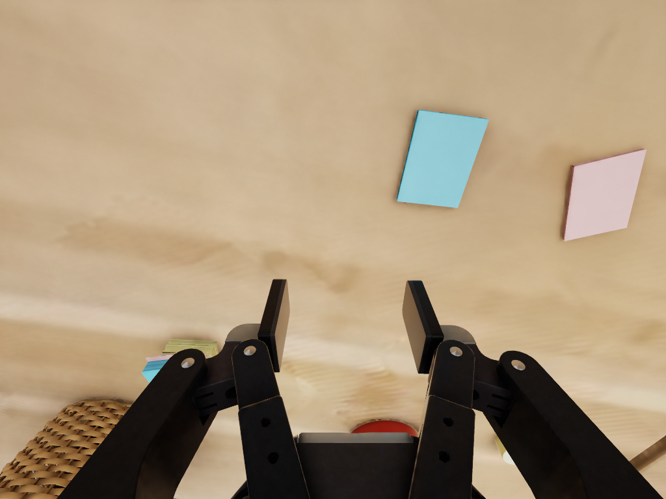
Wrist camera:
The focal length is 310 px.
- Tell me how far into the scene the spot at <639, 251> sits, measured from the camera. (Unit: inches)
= 8.3
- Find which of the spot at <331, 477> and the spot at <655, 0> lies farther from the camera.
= spot at <655, 0>
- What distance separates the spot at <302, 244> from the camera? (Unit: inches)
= 8.2
